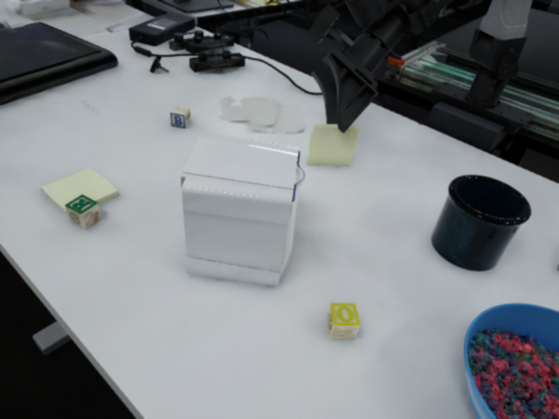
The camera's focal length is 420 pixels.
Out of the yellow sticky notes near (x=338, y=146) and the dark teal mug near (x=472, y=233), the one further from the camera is the yellow sticky notes.
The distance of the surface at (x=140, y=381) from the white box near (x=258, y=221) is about 19.9 cm.
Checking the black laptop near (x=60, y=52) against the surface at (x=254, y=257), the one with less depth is the surface at (x=254, y=257).
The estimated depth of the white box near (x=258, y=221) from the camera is 45.9 cm.
